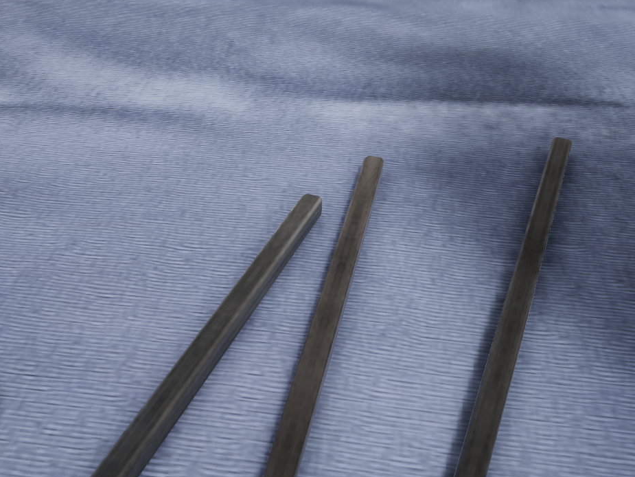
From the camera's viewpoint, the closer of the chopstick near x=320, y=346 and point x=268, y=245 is the chopstick near x=320, y=346.
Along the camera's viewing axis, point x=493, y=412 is 5.5 inches out.
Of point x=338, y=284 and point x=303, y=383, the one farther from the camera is point x=338, y=284.
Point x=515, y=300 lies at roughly 6.5 inches from the camera.
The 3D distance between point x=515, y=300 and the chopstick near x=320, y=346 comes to 1.9 inches.
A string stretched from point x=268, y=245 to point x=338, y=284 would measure 0.9 inches.
